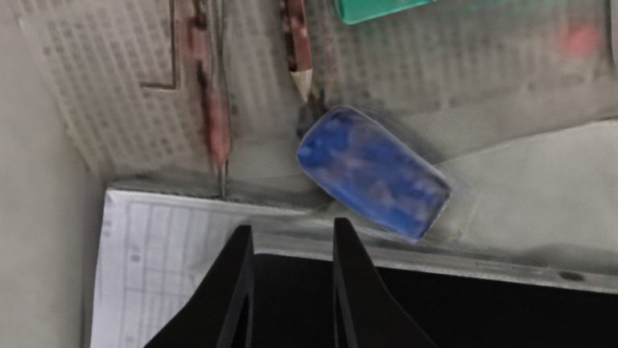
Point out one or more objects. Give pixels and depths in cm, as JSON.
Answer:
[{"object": "small blue eraser", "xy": [380, 163], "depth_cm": 18.3}, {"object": "pencil", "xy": [296, 35], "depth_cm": 17.4}]

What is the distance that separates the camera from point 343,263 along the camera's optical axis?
117 millimetres

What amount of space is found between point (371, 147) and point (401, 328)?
0.295 feet

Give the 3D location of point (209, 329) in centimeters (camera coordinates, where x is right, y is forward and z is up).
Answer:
(-1.6, 10.1, -2.6)

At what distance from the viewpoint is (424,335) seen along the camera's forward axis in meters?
0.096

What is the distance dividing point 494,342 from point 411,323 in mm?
131

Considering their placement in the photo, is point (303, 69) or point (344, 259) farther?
point (303, 69)

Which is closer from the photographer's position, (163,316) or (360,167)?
(360,167)

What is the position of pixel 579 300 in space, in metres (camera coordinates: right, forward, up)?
(0.092, 0.208, -0.043)

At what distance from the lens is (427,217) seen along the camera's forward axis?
191mm

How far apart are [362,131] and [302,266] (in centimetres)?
4.9

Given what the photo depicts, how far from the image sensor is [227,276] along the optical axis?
118 mm

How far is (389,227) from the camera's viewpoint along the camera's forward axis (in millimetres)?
193

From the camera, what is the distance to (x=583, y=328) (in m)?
0.214

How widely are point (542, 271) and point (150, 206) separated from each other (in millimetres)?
133

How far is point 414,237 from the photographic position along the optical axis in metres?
0.194

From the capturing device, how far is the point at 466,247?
0.212m

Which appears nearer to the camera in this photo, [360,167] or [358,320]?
[358,320]
